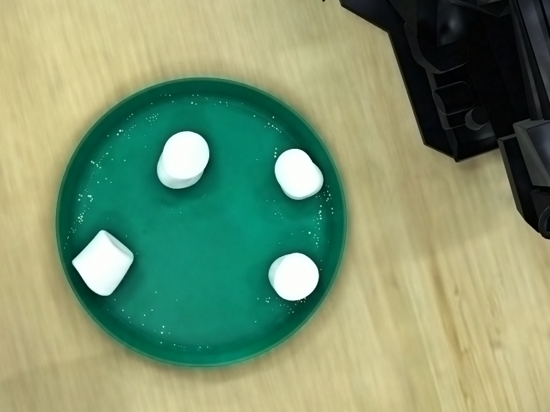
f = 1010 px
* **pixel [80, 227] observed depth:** 651 mm
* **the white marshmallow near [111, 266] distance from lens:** 622 mm
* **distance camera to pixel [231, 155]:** 662 mm
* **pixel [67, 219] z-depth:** 644 mm
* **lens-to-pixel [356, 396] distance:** 664 mm
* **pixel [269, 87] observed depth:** 672 mm
